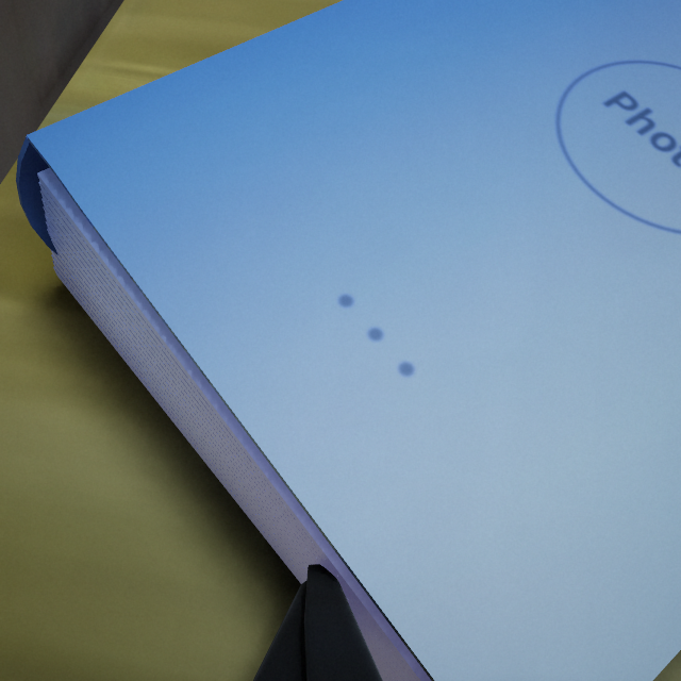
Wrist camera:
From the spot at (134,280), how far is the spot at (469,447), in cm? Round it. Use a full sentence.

The spot at (134,280) and the spot at (469,447) sit about 5 cm from each other.

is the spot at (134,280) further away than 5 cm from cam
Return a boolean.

True

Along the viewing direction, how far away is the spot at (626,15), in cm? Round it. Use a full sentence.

Measured from the camera, the spot at (626,15) is 16 cm away.

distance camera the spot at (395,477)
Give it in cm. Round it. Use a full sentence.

Measured from the camera, the spot at (395,477) is 10 cm away.

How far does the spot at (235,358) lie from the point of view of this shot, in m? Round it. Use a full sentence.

In this image, the depth of the spot at (235,358) is roughly 0.11 m.

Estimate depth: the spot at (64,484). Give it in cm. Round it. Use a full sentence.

The camera is separated from the spot at (64,484) by 14 cm.

